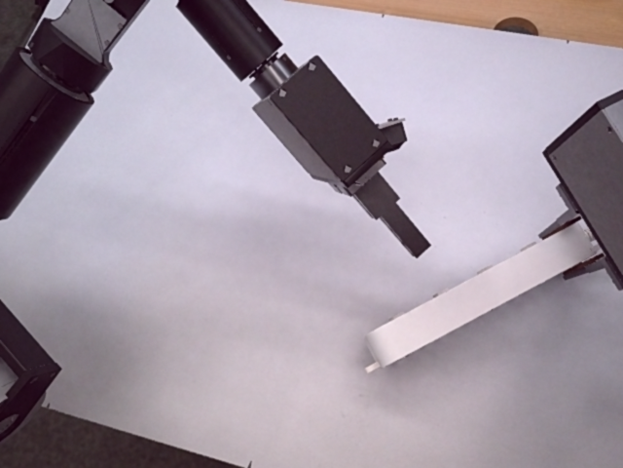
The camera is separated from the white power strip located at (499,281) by 56.4 cm.
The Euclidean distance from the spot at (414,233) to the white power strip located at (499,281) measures 7.9 cm.
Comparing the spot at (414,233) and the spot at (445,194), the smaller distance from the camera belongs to the spot at (414,233).
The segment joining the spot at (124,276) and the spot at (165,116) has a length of 18.7 cm.
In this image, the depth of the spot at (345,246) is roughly 67.3 cm.
